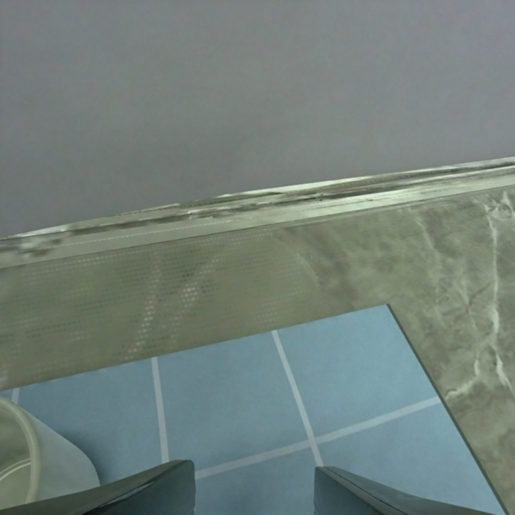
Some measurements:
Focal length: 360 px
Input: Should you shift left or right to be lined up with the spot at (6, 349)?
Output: left
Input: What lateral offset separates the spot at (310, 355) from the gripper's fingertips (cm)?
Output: 3.8 centimetres right
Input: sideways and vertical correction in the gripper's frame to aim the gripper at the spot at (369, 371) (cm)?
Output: 7.5 centimetres right / 7.5 centimetres down
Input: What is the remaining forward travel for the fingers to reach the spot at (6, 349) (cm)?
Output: 13.9 centimetres
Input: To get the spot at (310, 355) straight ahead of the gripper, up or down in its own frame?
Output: down
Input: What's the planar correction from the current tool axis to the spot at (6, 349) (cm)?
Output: 15.6 centimetres left / 5.9 centimetres down
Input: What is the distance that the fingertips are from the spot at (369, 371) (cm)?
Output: 17.4 centimetres
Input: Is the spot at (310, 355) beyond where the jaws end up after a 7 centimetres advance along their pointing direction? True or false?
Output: true
